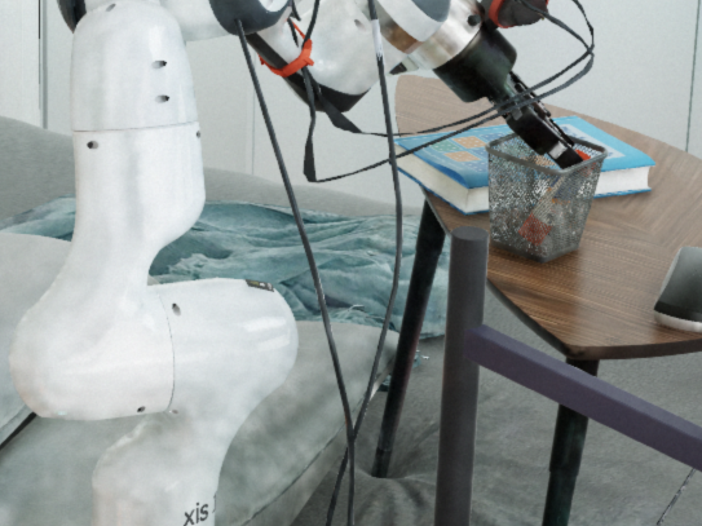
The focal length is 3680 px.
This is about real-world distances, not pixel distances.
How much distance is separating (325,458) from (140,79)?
1.146m

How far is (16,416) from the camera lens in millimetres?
3993

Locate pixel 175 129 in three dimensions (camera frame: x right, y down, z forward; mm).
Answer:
(-149, -113, 3125)

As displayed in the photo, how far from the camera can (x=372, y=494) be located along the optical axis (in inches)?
169.55

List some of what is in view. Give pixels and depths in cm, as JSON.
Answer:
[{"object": "grey mesh bin", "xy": [555, 247], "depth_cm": 374.4}, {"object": "black glasses case", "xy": [689, 309], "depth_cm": 359.9}]

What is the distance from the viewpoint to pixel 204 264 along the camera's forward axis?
4.774 m

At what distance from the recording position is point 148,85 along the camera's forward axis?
10.211ft

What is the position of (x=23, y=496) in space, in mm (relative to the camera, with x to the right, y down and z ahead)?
(-348, 249, 3901)

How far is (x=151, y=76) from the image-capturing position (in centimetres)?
311.4

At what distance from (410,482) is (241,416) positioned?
1.169 meters

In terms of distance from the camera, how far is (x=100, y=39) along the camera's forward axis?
3116 millimetres

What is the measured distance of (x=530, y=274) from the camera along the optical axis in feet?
12.179

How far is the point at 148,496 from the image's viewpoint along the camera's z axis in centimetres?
318.0
